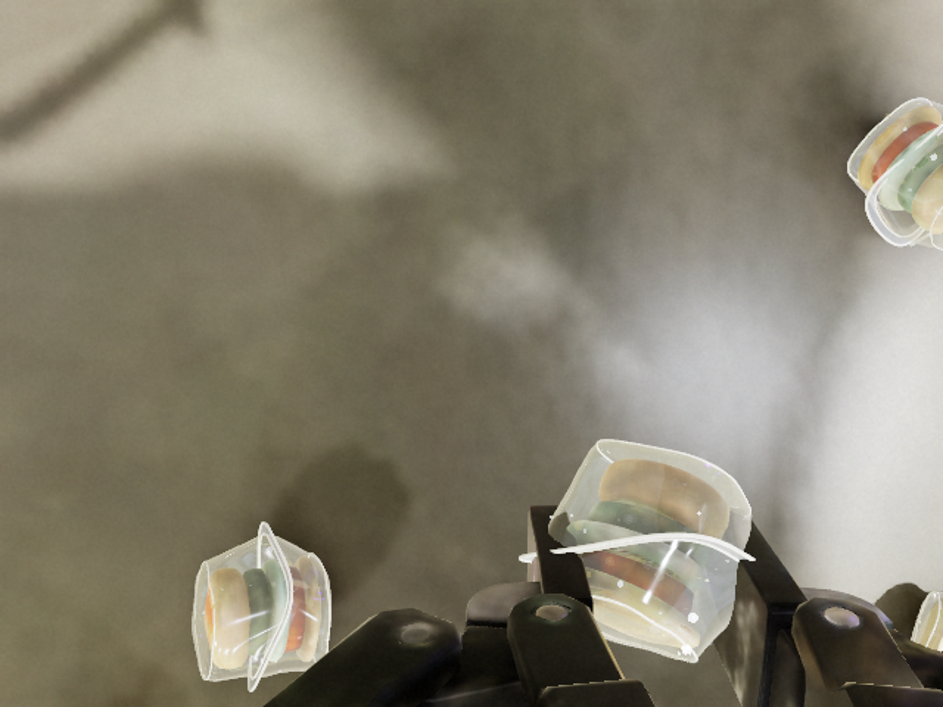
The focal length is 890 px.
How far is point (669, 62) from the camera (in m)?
0.250
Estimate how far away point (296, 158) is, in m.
0.251
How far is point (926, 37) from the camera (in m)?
0.250
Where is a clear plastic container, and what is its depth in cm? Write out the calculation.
Location: (638, 514)
Endpoints: (621, 643), (676, 451)
Size in pixels = √((676 − 621)² + (643 − 451)²) = 200 px
True size ≈ 3.5 cm
Distance = focal length × true size ÷ size in pixels = 890 × 3.5 ÷ 200 = 15.6 cm
